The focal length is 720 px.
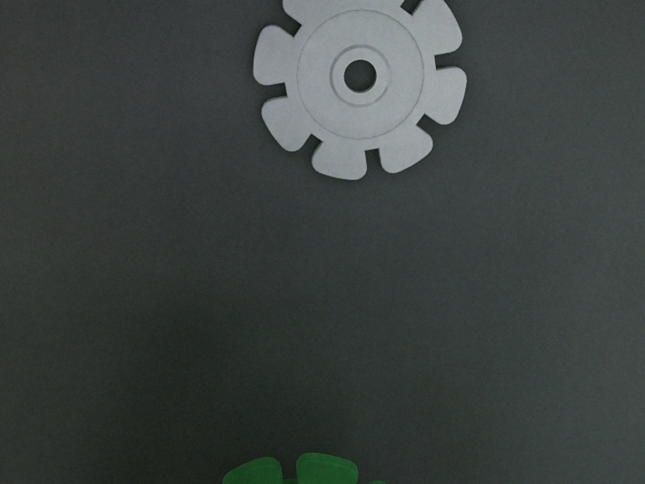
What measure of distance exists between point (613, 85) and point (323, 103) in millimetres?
45

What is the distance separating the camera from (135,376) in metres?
0.130

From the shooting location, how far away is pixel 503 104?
114 millimetres

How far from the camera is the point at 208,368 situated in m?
0.129

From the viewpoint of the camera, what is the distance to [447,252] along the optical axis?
0.400ft

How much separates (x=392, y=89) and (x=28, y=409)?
3.41 inches

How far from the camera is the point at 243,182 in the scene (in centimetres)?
11.7

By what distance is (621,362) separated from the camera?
13.0 centimetres

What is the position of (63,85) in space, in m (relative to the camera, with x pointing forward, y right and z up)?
(0.112, -0.040, 0.024)

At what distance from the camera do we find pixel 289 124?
0.367ft

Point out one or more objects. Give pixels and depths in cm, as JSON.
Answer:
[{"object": "white snowflake block", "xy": [400, 139], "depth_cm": 11.3}]

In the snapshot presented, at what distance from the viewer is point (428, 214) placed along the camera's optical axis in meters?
0.120

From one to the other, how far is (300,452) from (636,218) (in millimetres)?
73

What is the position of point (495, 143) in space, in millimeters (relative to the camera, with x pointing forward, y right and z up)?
(116, 28, 16)

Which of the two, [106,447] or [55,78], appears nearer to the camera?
[55,78]

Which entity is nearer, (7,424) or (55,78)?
(55,78)

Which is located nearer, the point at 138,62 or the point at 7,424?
the point at 138,62

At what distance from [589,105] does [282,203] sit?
0.168 ft
